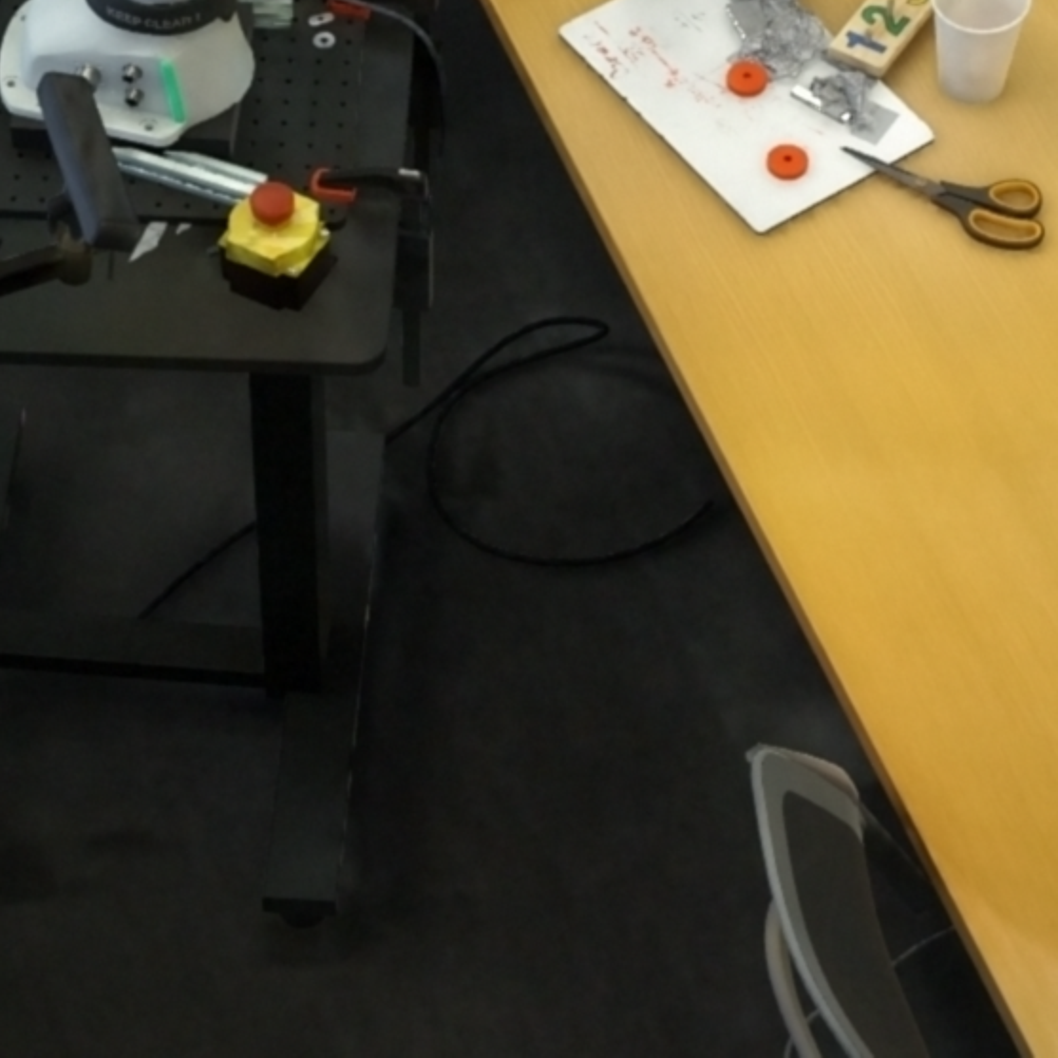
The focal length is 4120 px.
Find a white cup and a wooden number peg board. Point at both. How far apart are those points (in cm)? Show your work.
White cup: at (977, 33), depth ≈ 359.8 cm
Wooden number peg board: at (891, 0), depth ≈ 370.5 cm
Difference across the image ≈ 8.0 cm
Depth difference = 370.5 - 359.8 = 10.7 cm
Straight-line distance = √(difference across the image² + depth difference²) = √(8.0² + 10.7²) = 13.4 cm
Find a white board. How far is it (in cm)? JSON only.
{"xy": [696, 44], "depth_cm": 371.1}
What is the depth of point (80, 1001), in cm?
420.4
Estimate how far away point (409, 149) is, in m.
4.976
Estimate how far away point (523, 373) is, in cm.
475.9
